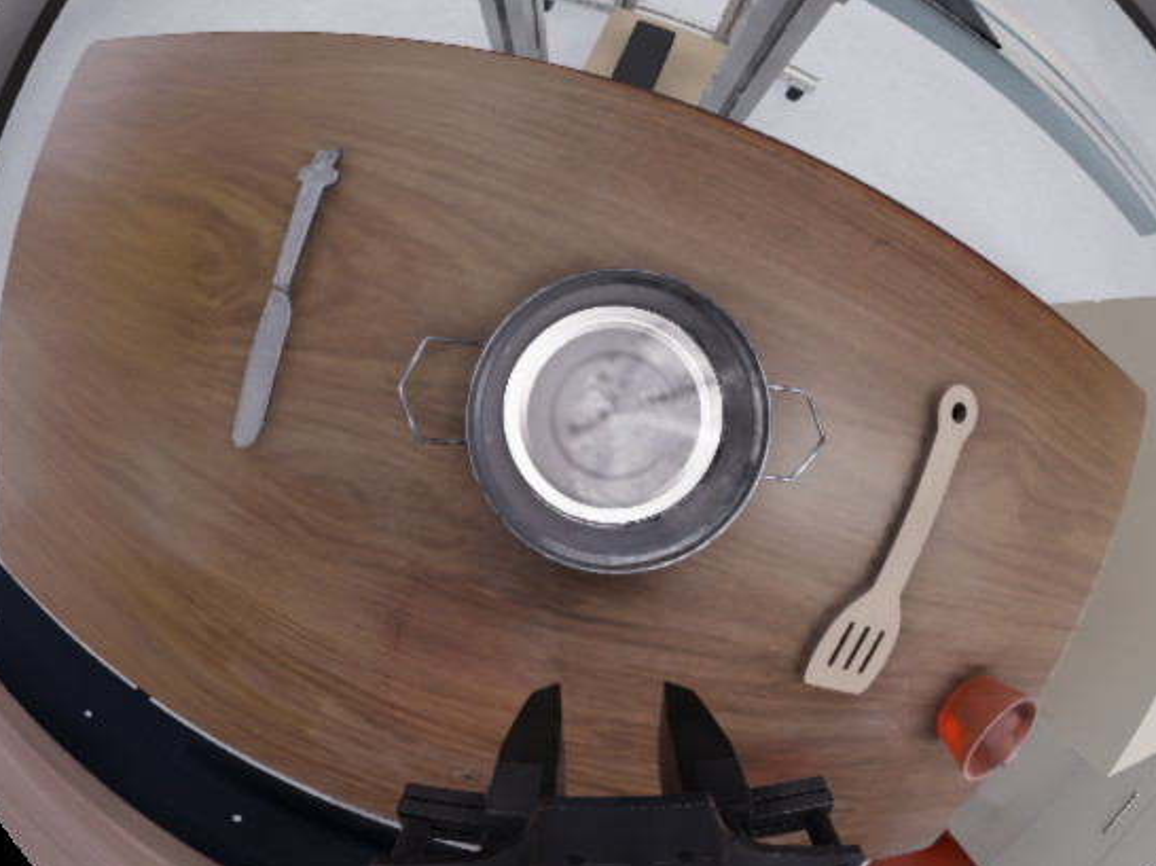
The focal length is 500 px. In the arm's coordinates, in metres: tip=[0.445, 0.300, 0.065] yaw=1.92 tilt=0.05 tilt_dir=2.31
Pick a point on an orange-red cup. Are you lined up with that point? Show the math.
Orange-red cup: at (991, 714)
Where the gripper would land: (601, 612)
Offset right in the picture ≈ 0.205 m
Offset up in the picture ≈ -0.076 m
Picture right, in the arm's axes = (cos(yaw), sin(yaw)) = (cos(1.92), sin(1.92)) = (-0.342, 0.940)
Picture up, in the arm's axes = (-sin(yaw), cos(yaw)) = (-0.940, -0.342)
Move = offset right × picture right + offset up × picture up = 0.205 × (-0.342, 0.940) + (-0.076) × (-0.940, -0.342) = (0.001, 0.219) m
Goal = tip + move = (0.445, 0.300) + (0.001, 0.219) = (0.446, 0.519) m
Length of the move = √(0.001² + 0.219²) = 0.219 m
Lined up (within 0.02 m)? 0.219 ≥ 0.02, so no
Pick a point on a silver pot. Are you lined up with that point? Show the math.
Silver pot: at (640, 430)
Where the gripper would land: (601, 612)
Offset right in the picture ≈ 0.014 m
Offset up in the picture ≈ 0.076 m
Picture right, in the arm's axes = (cos(yaw), sin(yaw)) = (cos(1.92), sin(1.92)) = (-0.342, 0.940)
Picture up, in the arm's axes = (-sin(yaw), cos(yaw)) = (-0.940, -0.342)
Move = offset right × picture right + offset up × picture up = 0.014 × (-0.342, 0.940) + 0.076 × (-0.940, -0.342) = (-0.076, -0.013) m
Goal = tip + move = (0.445, 0.300) + (-0.076, -0.013) = (0.369, 0.287) m
Length of the move = √((-0.076)² + (-0.013)²) = 0.077 m
Lined up (within 0.02 m)? 0.077 ≥ 0.02, so no
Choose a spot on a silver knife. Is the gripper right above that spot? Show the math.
Silver knife: at (272, 320)
Where the gripper would land: (601, 612)
Offset right in the picture ≈ -0.136 m
Offset up in the picture ≈ 0.120 m
Picture right, in the arm's axes = (cos(yaw), sin(yaw)) = (cos(1.92), sin(1.92)) = (-0.342, 0.940)
Picture up, in the arm's axes = (-sin(yaw), cos(yaw)) = (-0.940, -0.342)
Move = offset right × picture right + offset up × picture up = -0.136 × (-0.342, 0.940) + 0.120 × (-0.940, -0.342) = (-0.066, -0.169) m
Goal = tip + move = (0.445, 0.300) + (-0.066, -0.169) = (0.379, 0.131) m
Length of the move = √((-0.066)² + (-0.169)²) = 0.181 m
Lined up (within 0.02 m)? 0.181 ≥ 0.02, so no
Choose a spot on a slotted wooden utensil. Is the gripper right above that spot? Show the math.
Slotted wooden utensil: at (856, 634)
Where the gripper would land: (601, 612)
Offset right in the picture ≈ 0.116 m
Offset up in the picture ≈ -0.019 m
Picture right, in the arm's axes = (cos(yaw), sin(yaw)) = (cos(1.92), sin(1.92)) = (-0.342, 0.940)
Picture up, in the arm's axes = (-sin(yaw), cos(yaw)) = (-0.940, -0.342)
Move = offset right × picture right + offset up × picture up = 0.116 × (-0.342, 0.940) + (-0.019) × (-0.940, -0.342) = (-0.022, 0.116) m
Goal = tip + move = (0.445, 0.300) + (-0.022, 0.116) = (0.423, 0.416) m
Length of the move = √((-0.022)² + 0.116²) = 0.118 m
Lined up (within 0.02 m)? 0.118 ≥ 0.02, so no
